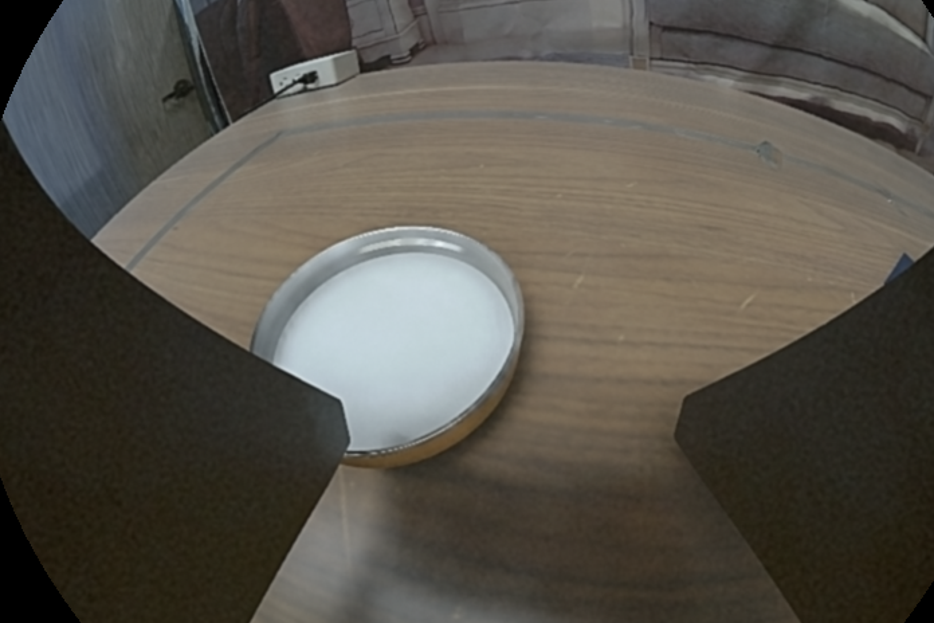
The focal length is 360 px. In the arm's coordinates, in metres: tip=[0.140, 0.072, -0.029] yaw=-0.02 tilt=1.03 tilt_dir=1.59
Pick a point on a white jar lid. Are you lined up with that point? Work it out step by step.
White jar lid: at (344, 313)
Going straight down, the gripper lands at: (517, 454)
Gap right in the image ≈ -0.059 m
Gap up in the image ≈ 0.049 m
Image right, in the arm's axes = (cos(yaw), sin(yaw)) = (cos(-0.02), sin(-0.02)) = (1.000, -0.020)
Image up, in the arm's axes = (-sin(yaw), cos(yaw)) = (0.020, 1.000)
Move = gap right × image right + gap up × image up = -0.059 × (1.000, -0.020) + 0.049 × (0.020, 1.000) = (-0.058, 0.050) m
Target = tip + move = (0.140, 0.072) + (-0.058, 0.050) = (0.082, 0.122) m
Distance to move = √((-0.058)² + 0.050²) = 0.077 m
Lined up (within 0.02 m)? 0.077 ≥ 0.02, so no
